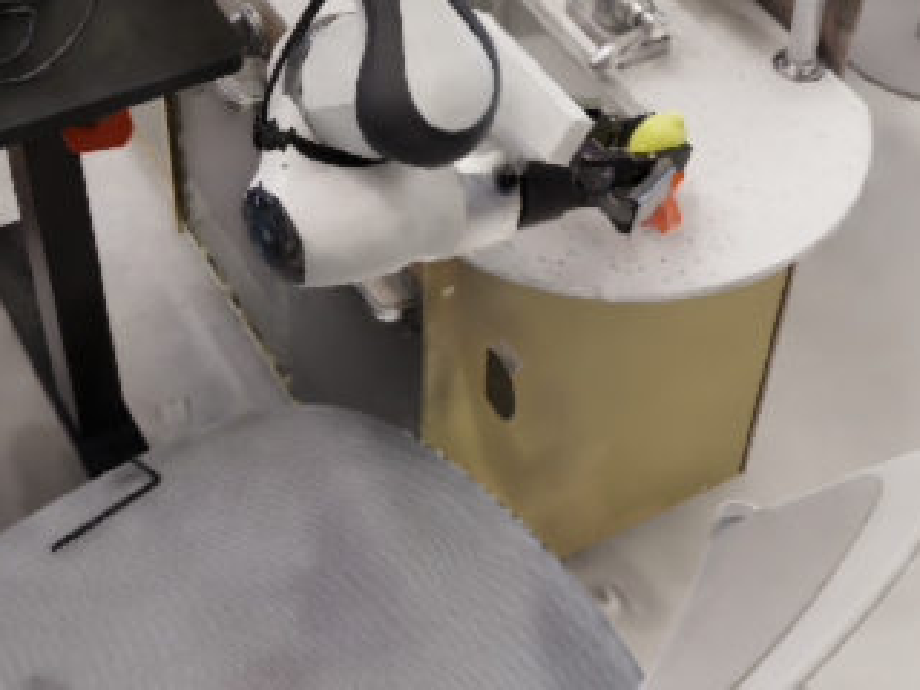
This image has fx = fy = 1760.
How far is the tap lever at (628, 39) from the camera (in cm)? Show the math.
Actual span ≈ 7.3 cm
Edges: (596, 71), (658, 10)
Span in the image = √((658 - 596)² + (71 - 10)²) = 87 px
Depth = focal length · actual span / span in the image = 1760 · 7.3 / 87 = 147.7 cm
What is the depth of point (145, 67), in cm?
125.9
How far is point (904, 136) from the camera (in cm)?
229.4
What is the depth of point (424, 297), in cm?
142.5
